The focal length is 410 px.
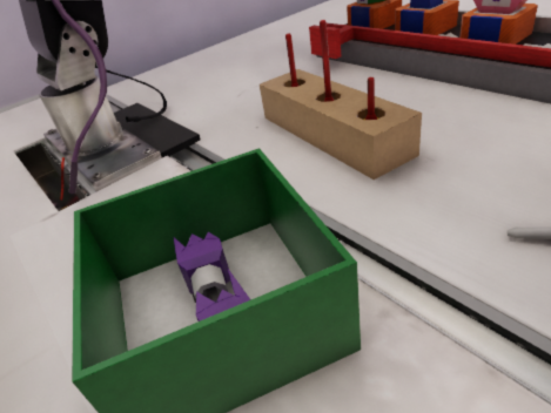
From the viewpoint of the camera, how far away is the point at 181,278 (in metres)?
0.29

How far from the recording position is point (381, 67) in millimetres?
567

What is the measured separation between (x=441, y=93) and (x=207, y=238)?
354 mm

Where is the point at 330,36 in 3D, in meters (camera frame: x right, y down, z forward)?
(0.074, -0.229, 0.556)

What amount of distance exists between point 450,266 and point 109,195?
31.5 centimetres

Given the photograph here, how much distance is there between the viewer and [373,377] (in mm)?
218

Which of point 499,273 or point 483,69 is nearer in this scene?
point 499,273

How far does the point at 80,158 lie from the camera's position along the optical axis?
0.46m

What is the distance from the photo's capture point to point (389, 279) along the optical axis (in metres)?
0.30

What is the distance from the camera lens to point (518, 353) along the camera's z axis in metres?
0.24

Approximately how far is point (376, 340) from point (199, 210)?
14.6 cm

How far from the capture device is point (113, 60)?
74.8cm

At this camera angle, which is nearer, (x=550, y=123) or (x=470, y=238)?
(x=470, y=238)

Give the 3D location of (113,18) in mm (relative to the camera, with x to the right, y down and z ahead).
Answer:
(-288, -335, 721)

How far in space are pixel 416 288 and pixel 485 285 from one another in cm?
4.5

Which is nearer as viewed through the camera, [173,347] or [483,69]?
[173,347]

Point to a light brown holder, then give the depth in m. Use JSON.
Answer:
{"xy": [318, 124], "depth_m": 0.405}

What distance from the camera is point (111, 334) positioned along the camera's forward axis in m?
0.23
